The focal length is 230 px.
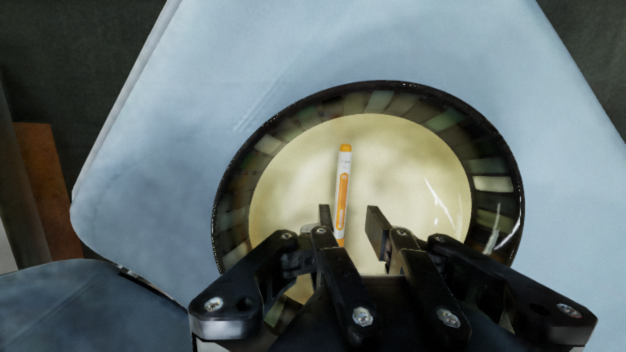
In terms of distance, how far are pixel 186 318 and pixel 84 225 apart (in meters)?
0.130

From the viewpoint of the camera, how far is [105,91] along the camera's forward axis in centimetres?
73.8

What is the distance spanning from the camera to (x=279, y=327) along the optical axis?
0.169 meters

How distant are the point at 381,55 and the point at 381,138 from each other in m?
0.059

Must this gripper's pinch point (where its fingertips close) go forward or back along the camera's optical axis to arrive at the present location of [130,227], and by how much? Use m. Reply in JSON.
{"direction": "forward", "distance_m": 0.021}

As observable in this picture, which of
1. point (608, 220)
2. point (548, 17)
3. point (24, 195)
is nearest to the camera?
point (608, 220)

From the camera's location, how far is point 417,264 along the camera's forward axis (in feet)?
0.300

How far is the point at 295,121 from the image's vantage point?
12.8 cm

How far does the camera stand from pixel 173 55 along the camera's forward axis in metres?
0.128

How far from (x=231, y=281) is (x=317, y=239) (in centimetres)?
4.4

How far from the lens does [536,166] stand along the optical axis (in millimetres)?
191

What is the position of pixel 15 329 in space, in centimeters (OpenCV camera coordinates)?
(-19.5, 10.0, 14.9)

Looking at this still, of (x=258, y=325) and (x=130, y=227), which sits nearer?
(x=258, y=325)

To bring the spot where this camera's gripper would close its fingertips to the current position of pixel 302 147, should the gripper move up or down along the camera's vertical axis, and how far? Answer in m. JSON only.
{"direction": "up", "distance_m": 0.051}

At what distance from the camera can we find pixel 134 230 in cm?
19.3

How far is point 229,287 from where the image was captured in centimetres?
8.1

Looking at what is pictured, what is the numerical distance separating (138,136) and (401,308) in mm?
178

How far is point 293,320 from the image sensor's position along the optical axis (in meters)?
0.074

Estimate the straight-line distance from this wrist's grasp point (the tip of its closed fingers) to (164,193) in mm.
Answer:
143

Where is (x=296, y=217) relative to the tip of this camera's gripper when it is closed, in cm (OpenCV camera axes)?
(-3.9, 0.4, 2.1)

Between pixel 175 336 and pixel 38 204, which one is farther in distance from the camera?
pixel 38 204

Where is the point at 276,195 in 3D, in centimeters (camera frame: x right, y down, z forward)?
(-2.8, 1.5, 17.8)

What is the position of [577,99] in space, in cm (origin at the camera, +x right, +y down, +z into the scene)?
(21.4, -6.2, 18.4)

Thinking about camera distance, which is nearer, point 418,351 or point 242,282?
point 418,351

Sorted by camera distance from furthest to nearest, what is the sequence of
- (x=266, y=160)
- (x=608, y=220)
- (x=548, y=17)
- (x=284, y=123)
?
(x=548, y=17) → (x=608, y=220) → (x=266, y=160) → (x=284, y=123)

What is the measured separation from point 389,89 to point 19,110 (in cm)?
119.8

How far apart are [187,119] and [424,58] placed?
6.76 inches
